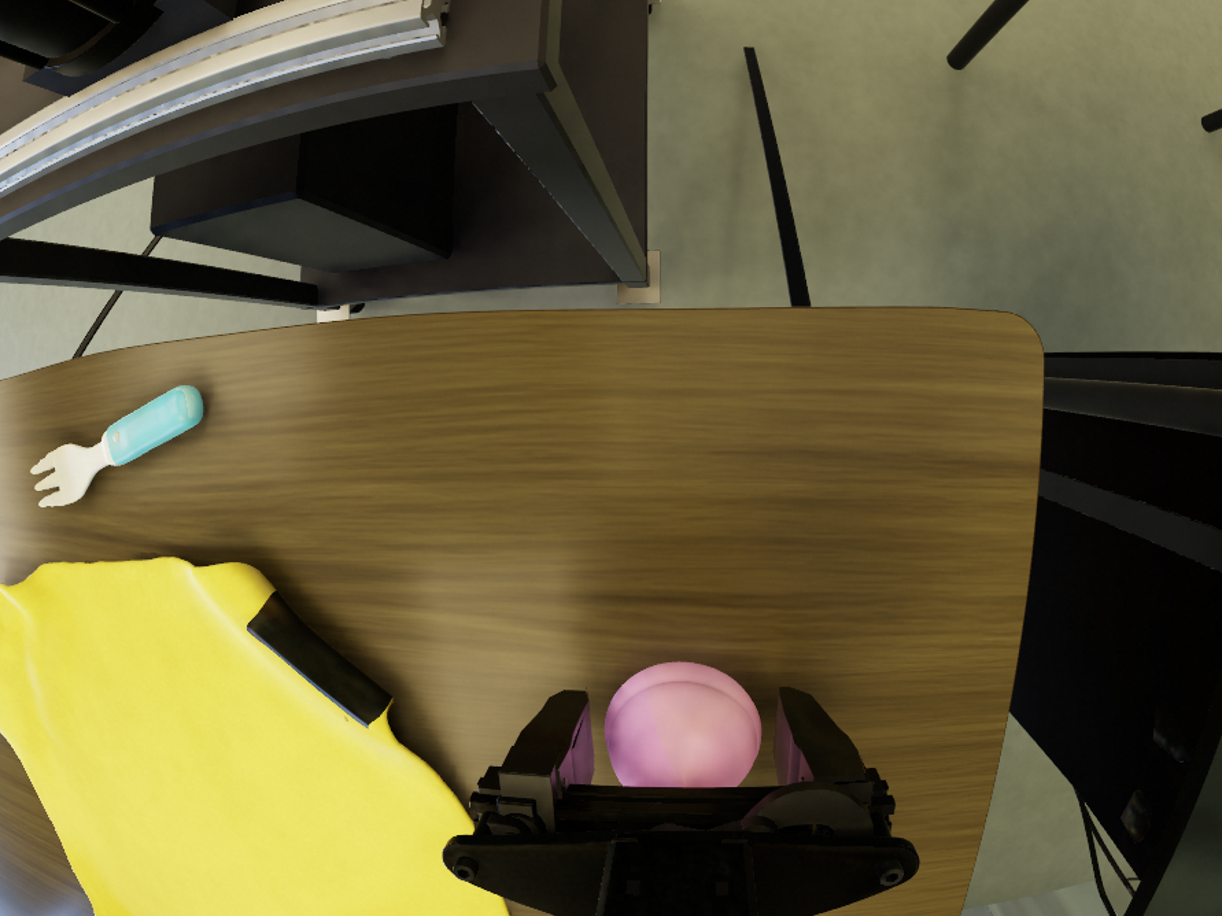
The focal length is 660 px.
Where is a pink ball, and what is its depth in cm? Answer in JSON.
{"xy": [694, 741], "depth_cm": 15.5}
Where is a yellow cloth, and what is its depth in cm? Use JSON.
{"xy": [242, 742], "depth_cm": 19.6}
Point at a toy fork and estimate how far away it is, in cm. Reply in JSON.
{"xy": [117, 446], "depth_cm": 16.8}
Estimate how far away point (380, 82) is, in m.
0.160
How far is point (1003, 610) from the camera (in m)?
0.190
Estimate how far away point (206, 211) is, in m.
0.385
